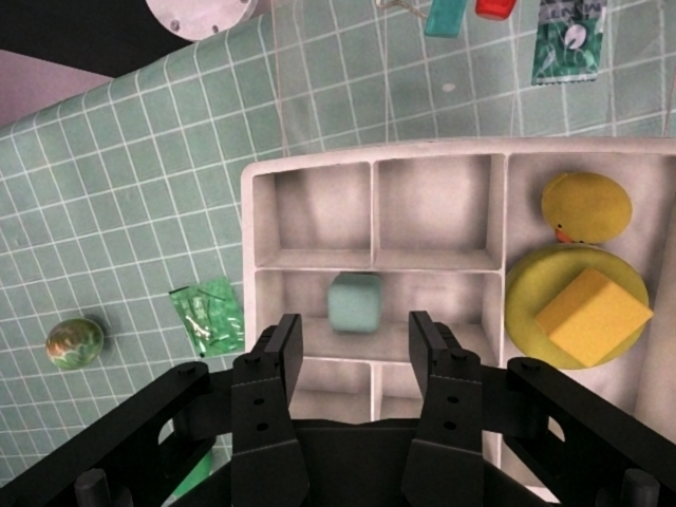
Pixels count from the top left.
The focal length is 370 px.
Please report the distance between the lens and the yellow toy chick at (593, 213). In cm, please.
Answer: The yellow toy chick at (593, 213) sits about 15.2 centimeters away.
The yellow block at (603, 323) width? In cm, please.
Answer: 3.5 centimeters or so.
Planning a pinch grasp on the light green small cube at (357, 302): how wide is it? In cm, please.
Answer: It's about 2.9 centimeters across.
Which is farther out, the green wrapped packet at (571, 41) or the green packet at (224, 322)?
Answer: The green packet is the farther one.
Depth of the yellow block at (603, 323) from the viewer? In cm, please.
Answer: About 15.9 centimeters from the camera.
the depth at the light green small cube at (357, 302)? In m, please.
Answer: 0.191 meters or so.
